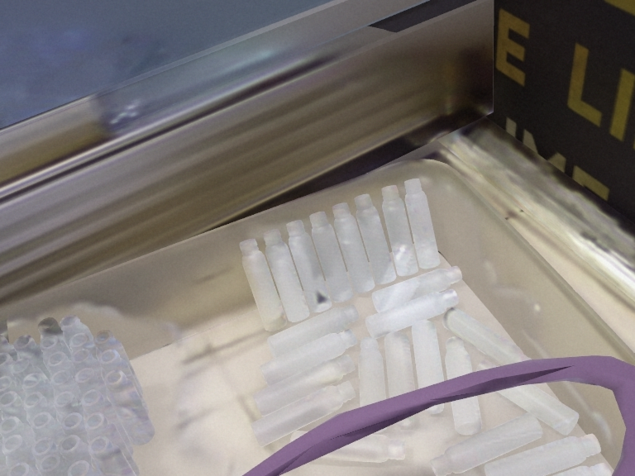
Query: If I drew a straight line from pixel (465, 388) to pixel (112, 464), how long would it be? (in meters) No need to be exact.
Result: About 0.30 metres
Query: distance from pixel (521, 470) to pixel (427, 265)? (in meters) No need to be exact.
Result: About 0.17 metres
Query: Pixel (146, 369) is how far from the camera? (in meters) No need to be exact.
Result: About 0.51 metres
